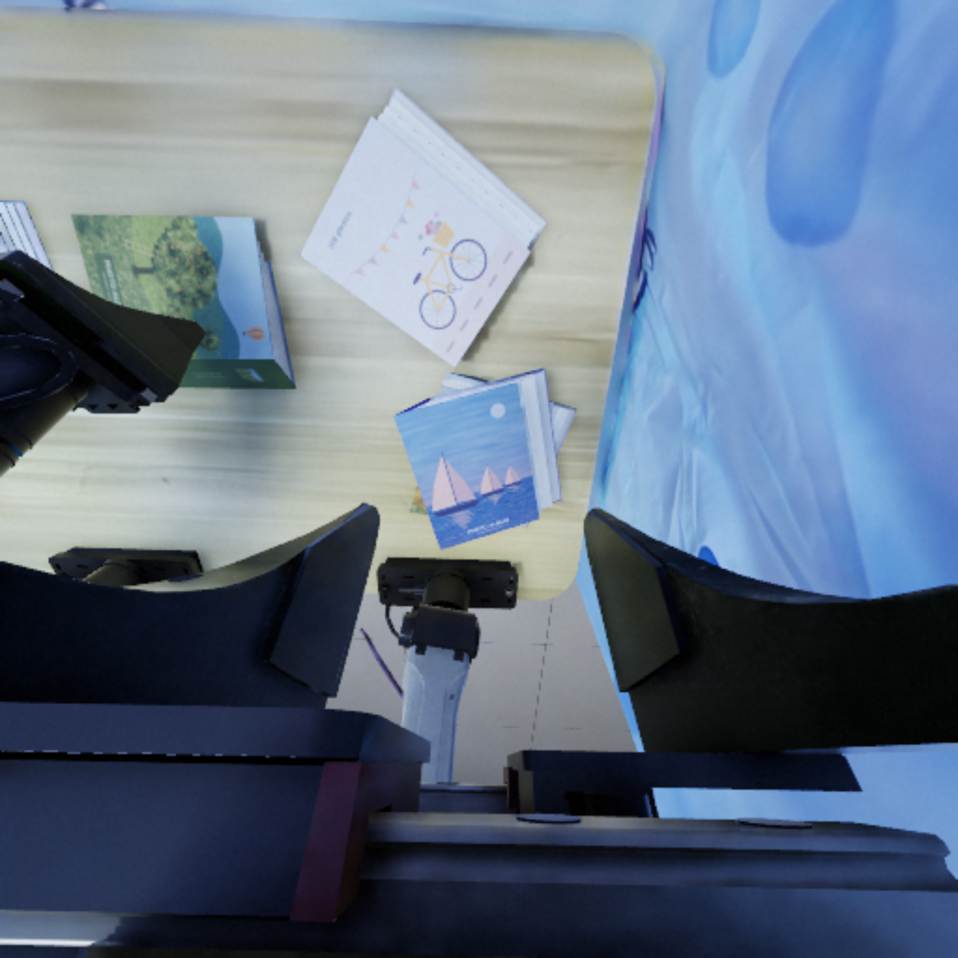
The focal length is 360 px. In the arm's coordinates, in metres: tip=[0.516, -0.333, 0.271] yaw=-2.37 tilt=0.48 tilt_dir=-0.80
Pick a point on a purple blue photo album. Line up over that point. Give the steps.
Purple blue photo album: at (487, 438)
Spot straight below the gripper: (482, 392)
Error right in the image ≈ 0.006 m
Error up in the image ≈ -0.049 m
Image right, in the arm's axes = (cos(yaw), sin(yaw)) = (cos(-2.37), sin(-2.37)) = (-0.717, -0.697)
Image up, in the arm's axes = (-sin(yaw), cos(yaw)) = (0.697, -0.717)
Move = error right · image right + error up · image up = 0.006 · (-0.717, -0.697) + (-0.049) · (0.697, -0.717) = (-0.038, 0.031) m
New position = tip + move = (0.516, -0.333) + (-0.038, 0.031) = (0.478, -0.302) m
Length of the move = √((-0.038)² + 0.031²) = 0.049 m
Lined up to begin with (within 0.02 m)? 0.049 ≥ 0.02, so no
